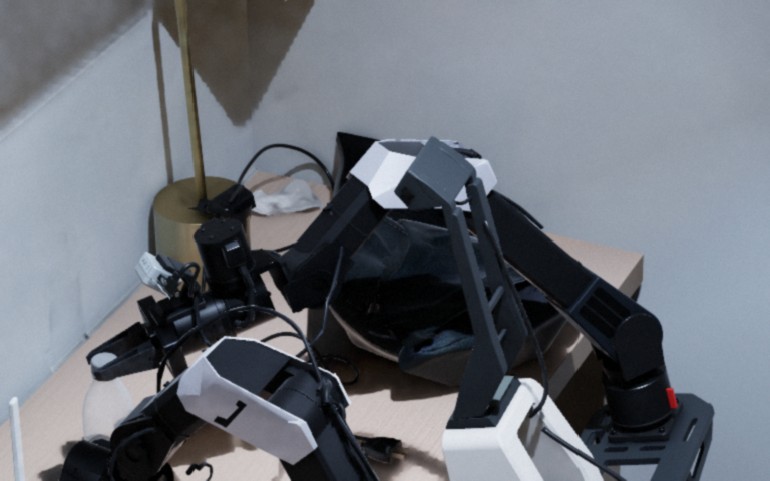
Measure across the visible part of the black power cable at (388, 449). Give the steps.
Real size ≈ 5.1 cm
Edge pixels: (363, 448), (407, 451)
Apparent size = √((407 - 363)² + (451 - 448)²) = 44 px
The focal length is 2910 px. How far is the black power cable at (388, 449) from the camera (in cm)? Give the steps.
Distance = focal length × real size / apparent size = 2910 × 5.1 / 44 = 337.3 cm
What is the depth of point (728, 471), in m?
3.83
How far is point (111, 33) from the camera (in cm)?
347.1
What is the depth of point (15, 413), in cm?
313.1
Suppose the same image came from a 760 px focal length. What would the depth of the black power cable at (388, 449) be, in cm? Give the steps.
Distance = focal length × real size / apparent size = 760 × 5.1 / 44 = 88.1 cm
